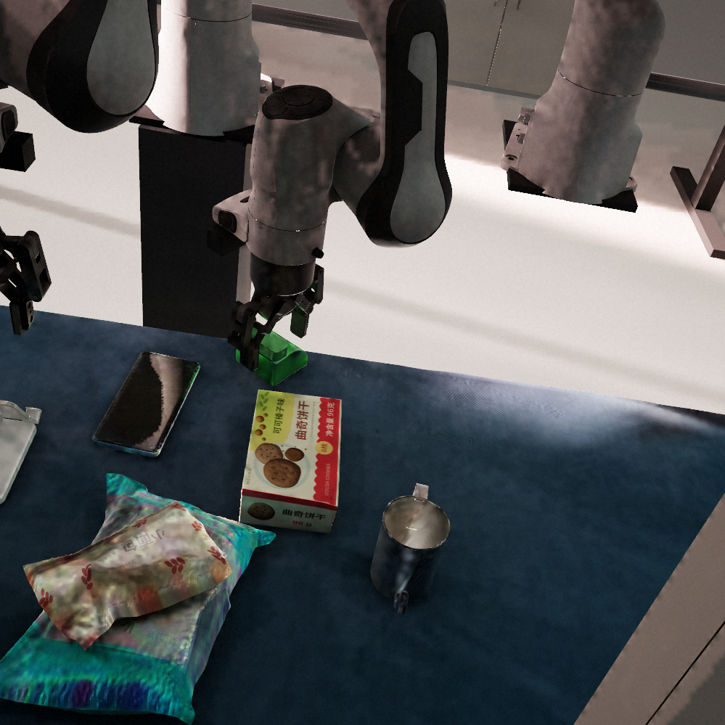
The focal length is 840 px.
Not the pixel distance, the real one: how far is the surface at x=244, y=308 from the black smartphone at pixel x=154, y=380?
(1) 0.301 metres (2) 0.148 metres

(2) 0.148 metres

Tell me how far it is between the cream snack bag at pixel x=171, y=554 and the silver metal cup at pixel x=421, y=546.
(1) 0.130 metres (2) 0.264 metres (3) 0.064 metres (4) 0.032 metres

(2) 0.264 metres

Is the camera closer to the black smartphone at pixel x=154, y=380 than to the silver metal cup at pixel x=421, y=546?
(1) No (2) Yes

(1) No

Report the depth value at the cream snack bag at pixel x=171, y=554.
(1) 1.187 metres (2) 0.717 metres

(2) 0.717 metres

